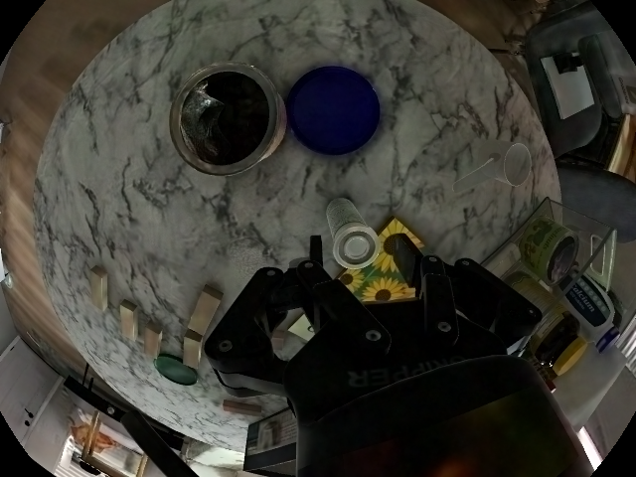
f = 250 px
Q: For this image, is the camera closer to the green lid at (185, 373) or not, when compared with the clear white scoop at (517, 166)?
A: No.
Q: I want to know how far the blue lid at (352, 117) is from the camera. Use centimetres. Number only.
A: 21
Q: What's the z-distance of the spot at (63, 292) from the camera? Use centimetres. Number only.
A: 28
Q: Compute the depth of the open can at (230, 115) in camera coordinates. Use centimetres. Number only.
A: 18
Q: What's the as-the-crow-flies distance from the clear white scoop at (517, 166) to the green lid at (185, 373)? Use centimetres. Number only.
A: 57
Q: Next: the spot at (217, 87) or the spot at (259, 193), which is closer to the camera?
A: spot at (217, 87)
